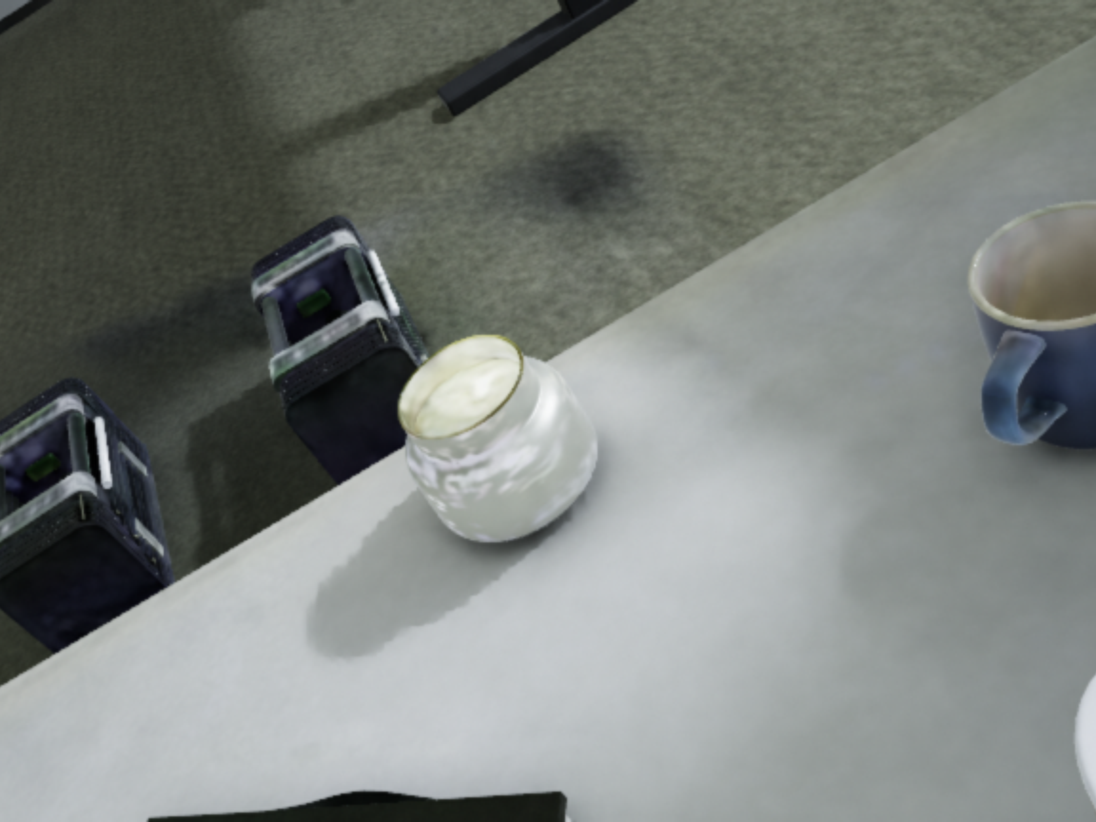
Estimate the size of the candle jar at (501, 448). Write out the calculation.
Physical size: about 9.1 cm
Edge pixels: (437, 352), (551, 523)
Size in pixels = sqrt((551 - 437)^2 + (523 - 352)^2) = 206 px
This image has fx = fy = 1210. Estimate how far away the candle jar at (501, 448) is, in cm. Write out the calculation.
Depth = focal length * physical size / size in pixels = 1210 * 9.1 / 206 = 53.5 cm
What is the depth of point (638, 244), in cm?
139.0
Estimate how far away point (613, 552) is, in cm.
49.1
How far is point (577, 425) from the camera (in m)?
0.511
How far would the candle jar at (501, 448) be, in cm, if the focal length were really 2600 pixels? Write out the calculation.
Depth = focal length * physical size / size in pixels = 2600 * 9.1 / 206 = 114.9 cm
